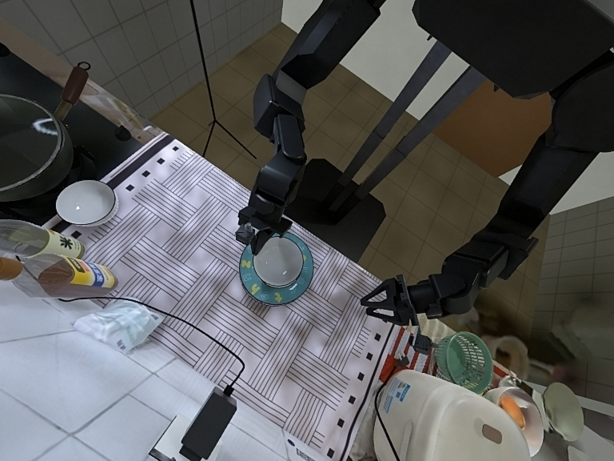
**Depth to the white ribbed bowl at (284, 257), please.**
About 0.58 m

**The brown capped cooking wine at (67, 275) vs the black power adapter at (203, 442), which is nearer the lens?**
The black power adapter

**Can you tell how far the white salt bag at (117, 327) is from the camera?**
About 0.43 m

**Tell me if the point at (332, 244) is beyond 1 m from the camera.**
Yes

**How much more distant than the point at (281, 141) is the point at (418, 364)?**
About 0.20 m

**Any idea how far the white salt bag at (117, 327) is from the brown capped cooking wine at (67, 275)?**
About 0.12 m

**Range to the green plastic basket at (450, 350)?**
About 0.69 m

**Of the point at (568, 98) and the point at (258, 258), which sits deeper in the scene?**
The point at (258, 258)

